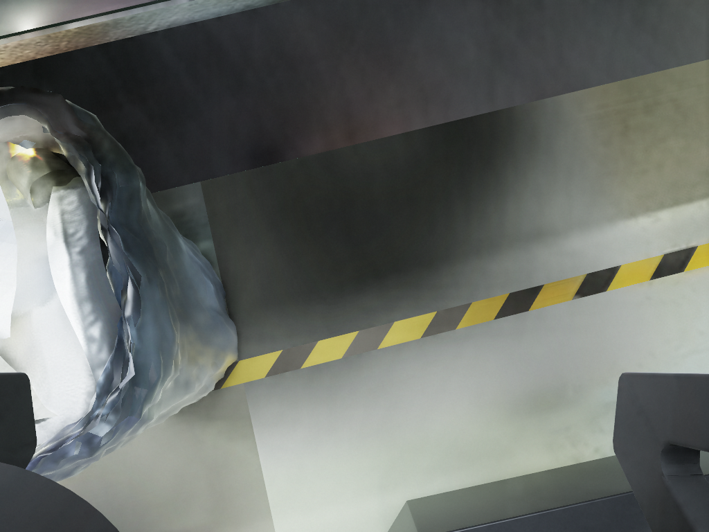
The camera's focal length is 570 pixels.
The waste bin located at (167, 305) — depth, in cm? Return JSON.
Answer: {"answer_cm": 55.6}
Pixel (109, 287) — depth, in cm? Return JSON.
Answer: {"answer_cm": 50.1}
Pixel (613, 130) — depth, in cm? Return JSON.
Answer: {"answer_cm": 112.8}
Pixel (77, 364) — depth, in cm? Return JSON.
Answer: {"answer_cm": 51.9}
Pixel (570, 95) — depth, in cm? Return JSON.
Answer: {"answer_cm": 114.0}
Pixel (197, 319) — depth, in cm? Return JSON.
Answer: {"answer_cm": 76.1}
